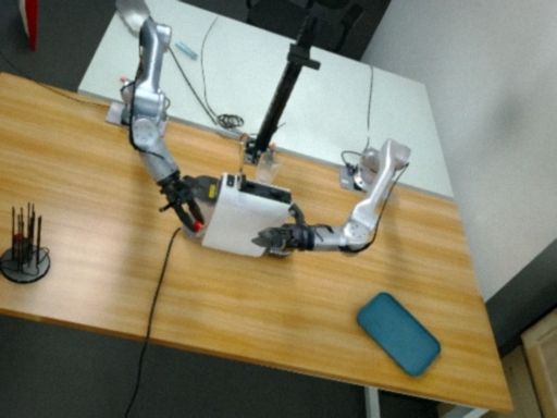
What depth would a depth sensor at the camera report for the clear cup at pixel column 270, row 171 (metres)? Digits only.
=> 1.73
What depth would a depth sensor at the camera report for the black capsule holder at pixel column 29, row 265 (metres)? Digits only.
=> 1.31
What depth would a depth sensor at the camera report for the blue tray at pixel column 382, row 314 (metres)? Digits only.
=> 1.58
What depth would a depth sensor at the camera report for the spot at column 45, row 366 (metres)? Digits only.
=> 1.91
